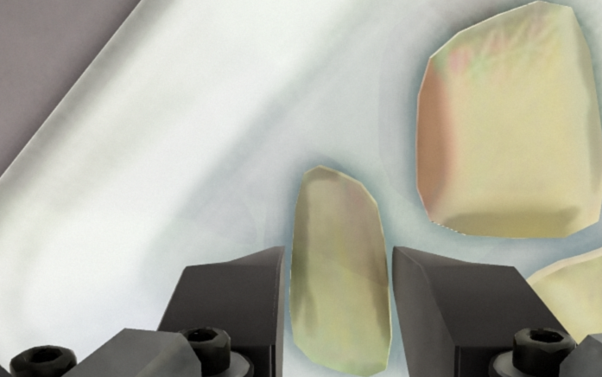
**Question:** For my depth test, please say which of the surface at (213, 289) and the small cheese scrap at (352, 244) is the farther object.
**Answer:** The small cheese scrap at (352, 244)

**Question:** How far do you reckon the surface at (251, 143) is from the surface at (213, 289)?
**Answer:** 5.3 cm

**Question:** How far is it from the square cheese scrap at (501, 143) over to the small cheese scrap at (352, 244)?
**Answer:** 3.0 cm

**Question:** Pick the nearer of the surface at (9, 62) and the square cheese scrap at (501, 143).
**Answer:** The square cheese scrap at (501, 143)

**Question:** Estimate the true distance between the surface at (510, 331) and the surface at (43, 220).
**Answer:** 8.6 cm

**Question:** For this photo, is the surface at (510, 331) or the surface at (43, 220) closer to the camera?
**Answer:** The surface at (510, 331)

